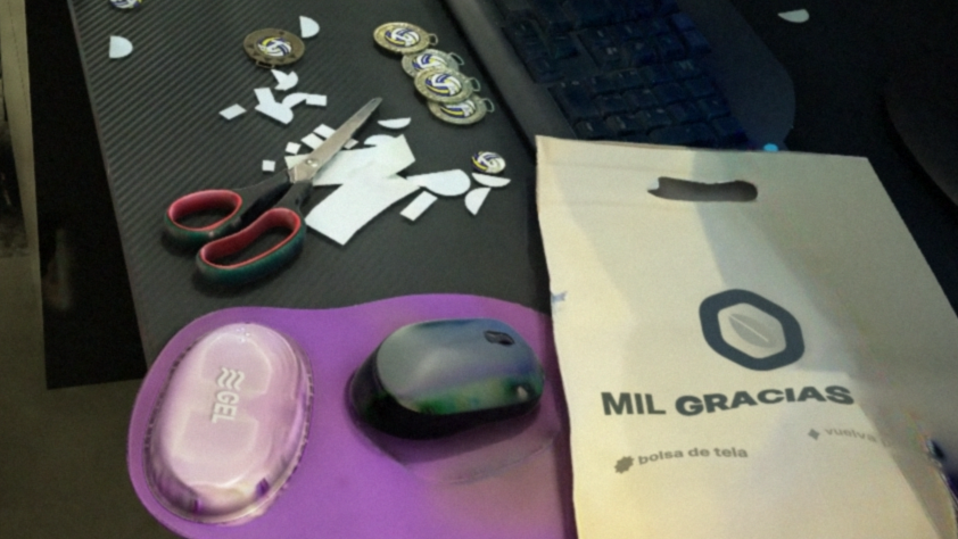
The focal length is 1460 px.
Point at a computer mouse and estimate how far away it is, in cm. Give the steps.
Position in the image: (418, 388)
Edges: (351, 399), (535, 353)
Span in pixels = sqrt((535 - 351)**2 + (399 - 353)**2) = 190 px
Physical span ~ 9.2 cm
Depth = focal length * physical span / span in pixels = 1460 * 9.2 / 190 = 70.7 cm
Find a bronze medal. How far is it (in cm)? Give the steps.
Position in the image: (281, 49)
Edges: (243, 48), (304, 48)
Span in pixels = 304 - 243 = 61 px
Physical span ~ 3.7 cm
Depth = focal length * physical span / span in pixels = 1460 * 3.7 / 61 = 88.6 cm
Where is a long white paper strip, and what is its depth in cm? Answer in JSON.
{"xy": [346, 200], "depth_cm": 78.6}
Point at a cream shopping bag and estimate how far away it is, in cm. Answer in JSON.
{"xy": [794, 282], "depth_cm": 74.5}
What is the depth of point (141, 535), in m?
1.591
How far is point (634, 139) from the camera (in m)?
0.830
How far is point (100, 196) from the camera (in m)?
1.535
